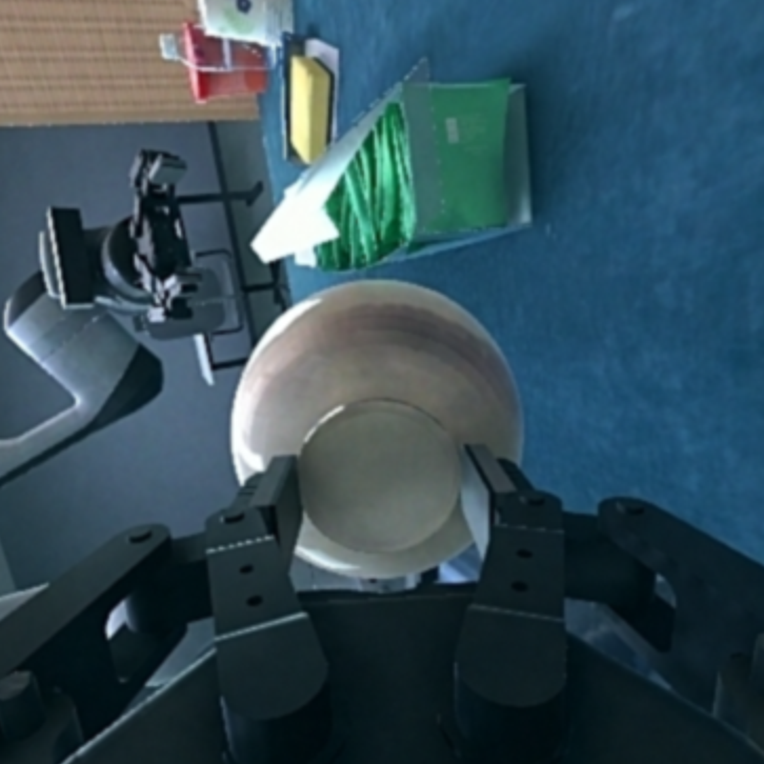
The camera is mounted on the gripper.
Relative to the gripper, how far over to the left or right is the clear box at 461,123? -> 0.058 m right, more or less.
How far must the jaws travel forward to reach the level of the clear box at 461,123? -> About 0.236 m along the axis.
Using the camera on my hand, how far up or down is the clear box at 461,123 from where I point? -> 0.154 m up in the wrist view.
